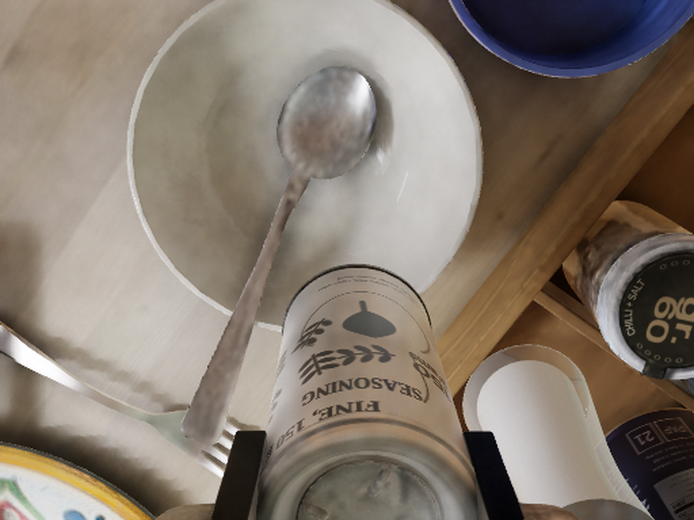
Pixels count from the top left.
- My fingers vs the fork: how far apart, left to right? Use centimeters.
= 9.2 to the left
- Does the spoon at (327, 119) lie closer than 9 cm to the tips of the claw?
= No.
- What's the along-axis gap between the gripper tips and the fork? Use centimeters. Number only.
= 19.5
